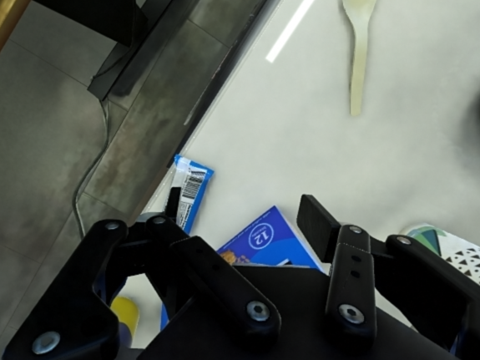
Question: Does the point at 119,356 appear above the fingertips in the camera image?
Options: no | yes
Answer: no

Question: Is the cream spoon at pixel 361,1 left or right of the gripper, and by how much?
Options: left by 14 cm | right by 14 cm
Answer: right by 14 cm

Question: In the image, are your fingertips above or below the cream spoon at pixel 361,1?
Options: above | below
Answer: below

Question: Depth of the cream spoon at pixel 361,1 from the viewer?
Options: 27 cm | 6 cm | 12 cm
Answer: 27 cm

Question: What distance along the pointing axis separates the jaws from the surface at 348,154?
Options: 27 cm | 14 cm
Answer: 14 cm

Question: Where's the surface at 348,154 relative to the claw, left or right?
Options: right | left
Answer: right

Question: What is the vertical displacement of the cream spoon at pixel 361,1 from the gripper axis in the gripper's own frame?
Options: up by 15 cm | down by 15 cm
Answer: up by 15 cm

